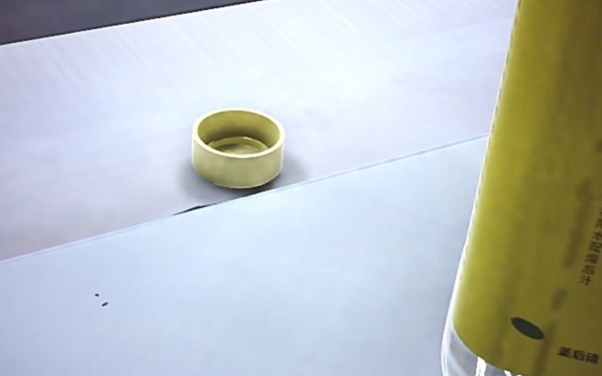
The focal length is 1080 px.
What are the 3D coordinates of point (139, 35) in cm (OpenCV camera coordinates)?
(-6.6, -6.2, 44.0)

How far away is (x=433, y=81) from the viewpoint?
0.427 m

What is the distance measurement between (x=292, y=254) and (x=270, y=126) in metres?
0.131

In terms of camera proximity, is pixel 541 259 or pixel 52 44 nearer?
pixel 541 259

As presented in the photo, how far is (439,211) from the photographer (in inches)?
10.39

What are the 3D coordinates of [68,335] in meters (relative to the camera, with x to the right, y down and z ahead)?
(-0.047, 0.030, 0.218)

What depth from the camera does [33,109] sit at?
0.387 metres

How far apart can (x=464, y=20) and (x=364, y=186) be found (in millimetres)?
225

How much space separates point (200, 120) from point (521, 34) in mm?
213

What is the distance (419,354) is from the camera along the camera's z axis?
22.2cm

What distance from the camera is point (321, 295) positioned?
0.769ft

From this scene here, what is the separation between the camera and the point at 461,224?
260 millimetres

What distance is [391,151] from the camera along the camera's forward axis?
1.256 ft

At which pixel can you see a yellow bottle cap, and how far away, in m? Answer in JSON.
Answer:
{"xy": [234, 136], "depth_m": 0.376}

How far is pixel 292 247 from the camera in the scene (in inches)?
9.74

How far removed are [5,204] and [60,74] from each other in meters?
0.085

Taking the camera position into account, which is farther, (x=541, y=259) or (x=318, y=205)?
(x=318, y=205)

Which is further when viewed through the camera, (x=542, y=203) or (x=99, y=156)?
(x=99, y=156)
